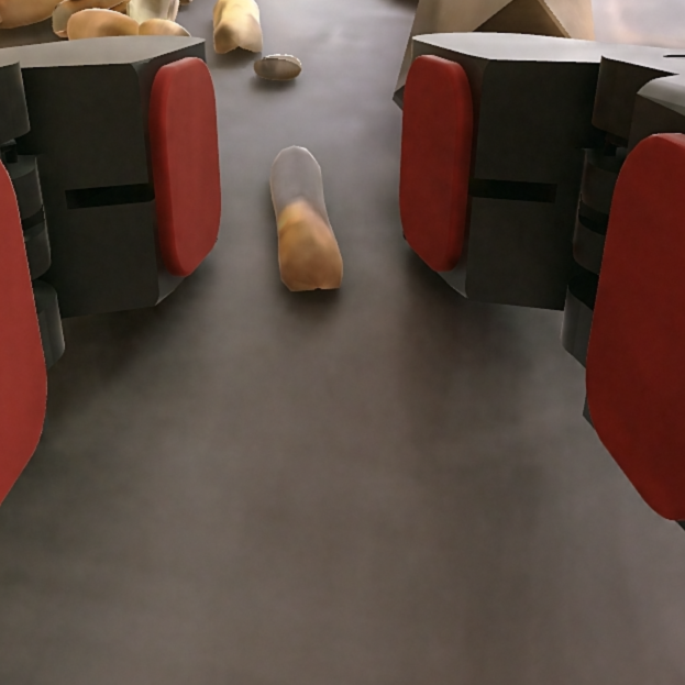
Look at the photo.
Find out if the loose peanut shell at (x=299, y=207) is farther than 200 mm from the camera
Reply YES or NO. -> NO
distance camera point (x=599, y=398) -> Roughly 91 mm
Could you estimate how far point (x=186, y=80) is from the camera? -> Roughly 131 mm
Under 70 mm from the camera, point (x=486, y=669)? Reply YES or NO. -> NO
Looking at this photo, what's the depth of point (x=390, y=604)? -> Roughly 115 mm
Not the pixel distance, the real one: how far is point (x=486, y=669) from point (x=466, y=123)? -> Roughly 79 mm
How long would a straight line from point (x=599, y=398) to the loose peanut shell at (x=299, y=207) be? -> Roughly 93 mm
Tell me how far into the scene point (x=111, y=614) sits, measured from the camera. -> Roughly 112 mm
